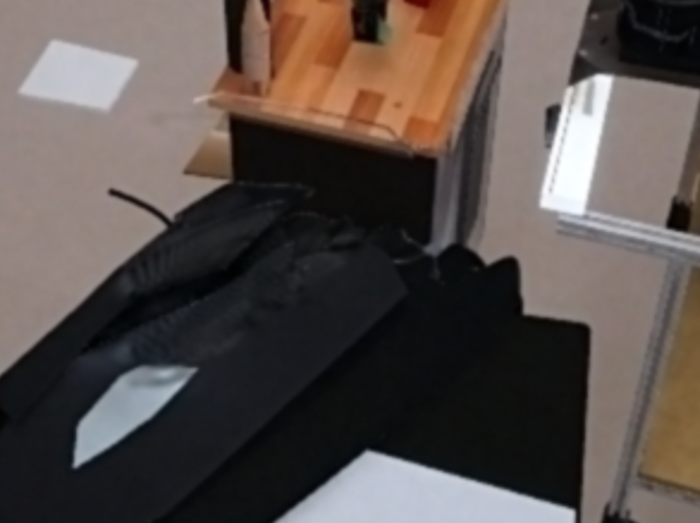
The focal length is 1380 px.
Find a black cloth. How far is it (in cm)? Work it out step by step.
Position in the image: (228, 345)
Edge pixels: (106, 279), (300, 501)
Size in the image = √((300 - 106)² + (501 - 279)²) = 295 px
True size ≈ 26.9 cm
Distance = focal length · true size / size in the image = 1380 · 26.9 / 295 = 125.8 cm
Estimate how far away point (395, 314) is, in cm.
124.1
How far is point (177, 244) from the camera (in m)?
1.290
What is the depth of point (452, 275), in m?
1.290
